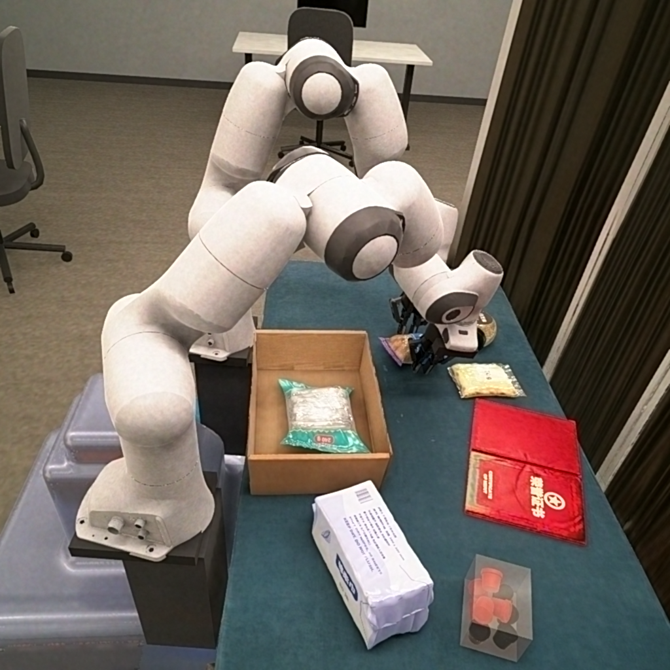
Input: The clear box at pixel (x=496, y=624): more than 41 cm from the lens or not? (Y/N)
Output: Y
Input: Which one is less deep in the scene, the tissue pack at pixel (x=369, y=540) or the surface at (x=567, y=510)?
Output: the tissue pack at pixel (x=369, y=540)
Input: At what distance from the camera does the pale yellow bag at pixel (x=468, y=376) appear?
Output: 127.2 cm
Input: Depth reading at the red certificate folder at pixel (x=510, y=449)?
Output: 113.4 cm
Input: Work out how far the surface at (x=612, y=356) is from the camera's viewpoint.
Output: 158.9 cm
